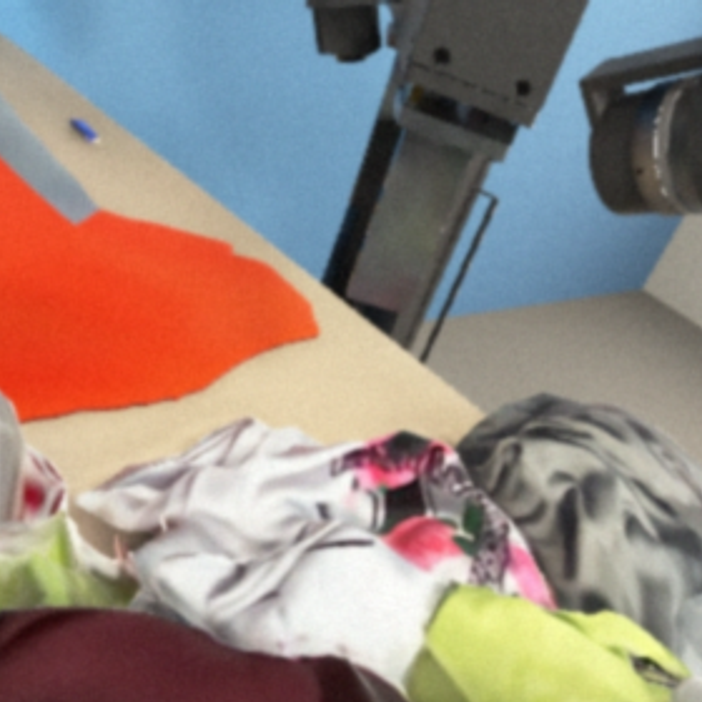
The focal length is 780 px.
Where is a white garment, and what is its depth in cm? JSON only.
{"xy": [254, 540], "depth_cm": 30.3}
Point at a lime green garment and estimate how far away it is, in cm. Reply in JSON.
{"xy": [485, 680], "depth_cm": 26.5}
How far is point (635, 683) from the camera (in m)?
0.262
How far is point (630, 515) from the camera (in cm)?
34.7
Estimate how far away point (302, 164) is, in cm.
171.4
